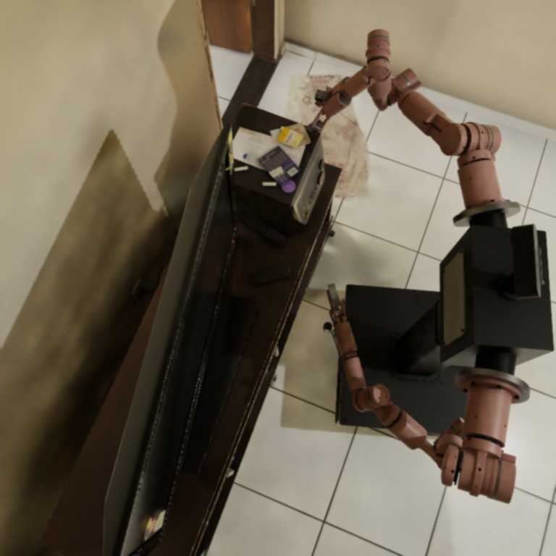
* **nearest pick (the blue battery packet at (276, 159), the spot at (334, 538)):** blue battery packet at (276, 159)
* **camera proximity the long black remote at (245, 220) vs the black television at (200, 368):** black television
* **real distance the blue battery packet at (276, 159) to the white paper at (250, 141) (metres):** 0.11
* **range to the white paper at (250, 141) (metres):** 1.82
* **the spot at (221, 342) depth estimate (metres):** 1.83
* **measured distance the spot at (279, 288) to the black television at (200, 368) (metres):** 0.40
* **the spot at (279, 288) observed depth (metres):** 1.90
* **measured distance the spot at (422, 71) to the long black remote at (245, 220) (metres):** 1.45
